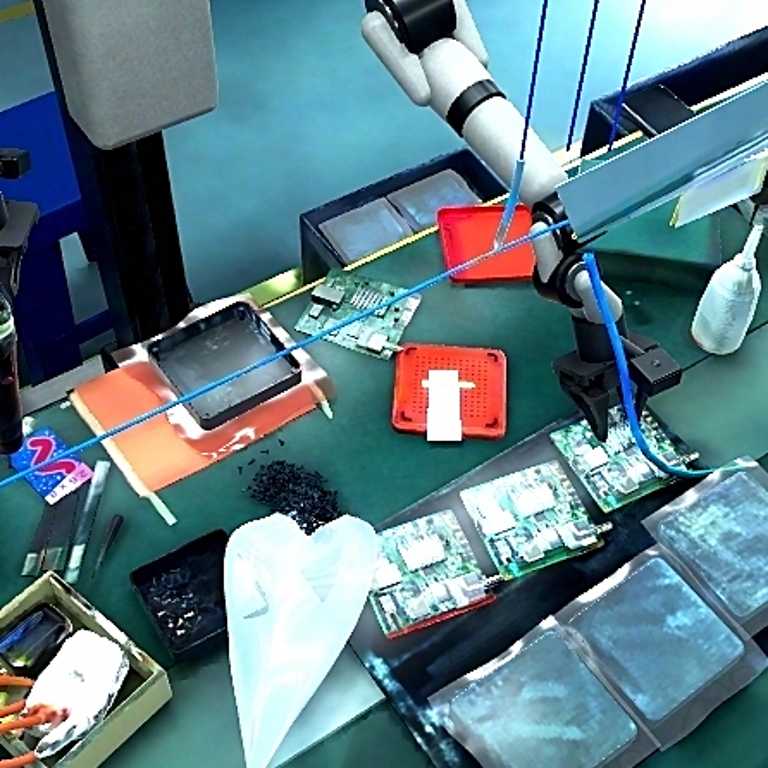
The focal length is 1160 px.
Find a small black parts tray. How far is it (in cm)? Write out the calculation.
Position in the image: (205, 550)
Opposite edges: (174, 549), (220, 642)
Apparent span = sqrt((220 - 174)^2 + (642 - 549)^2) = 104 px
Actual span ≈ 10.9 cm
Depth = focal length * actual span / apparent span = 1160 * 10.9 / 104 = 121.6 cm
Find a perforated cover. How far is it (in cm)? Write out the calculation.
Position in the image: (476, 390)
Opposite edges: (394, 389), (506, 397)
Apparent span = sqrt((506 - 394)^2 + (397 - 389)^2) = 112 px
Actual span ≈ 12.8 cm
Depth = focal length * actual span / apparent span = 1160 * 12.8 / 112 = 132.6 cm
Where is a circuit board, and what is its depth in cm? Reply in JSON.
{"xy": [526, 505], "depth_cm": 124.0}
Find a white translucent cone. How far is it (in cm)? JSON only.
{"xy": [293, 627], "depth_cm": 107.0}
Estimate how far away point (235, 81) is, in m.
2.816
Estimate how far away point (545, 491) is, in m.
1.248
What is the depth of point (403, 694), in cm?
111.7
